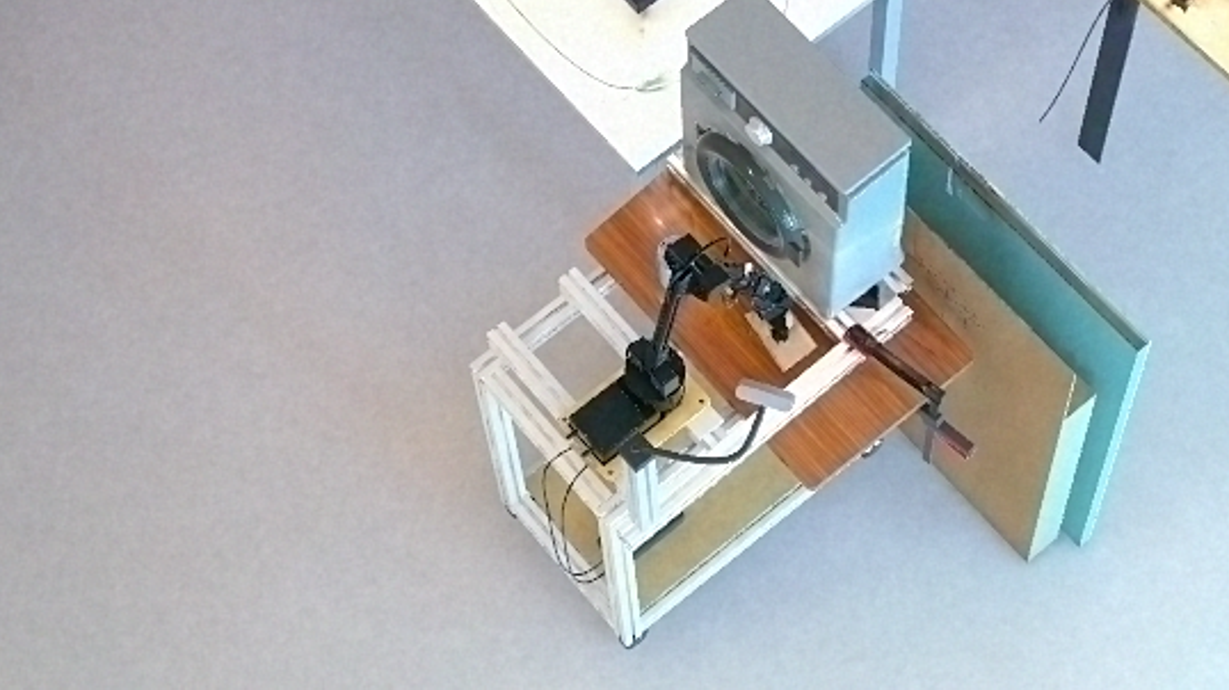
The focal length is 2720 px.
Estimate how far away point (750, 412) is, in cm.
452.2
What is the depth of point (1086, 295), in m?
4.437
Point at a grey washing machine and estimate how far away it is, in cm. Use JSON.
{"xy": [837, 142], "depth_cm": 420.1}
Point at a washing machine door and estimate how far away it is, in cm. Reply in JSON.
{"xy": [775, 225], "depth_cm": 444.4}
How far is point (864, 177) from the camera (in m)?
4.171
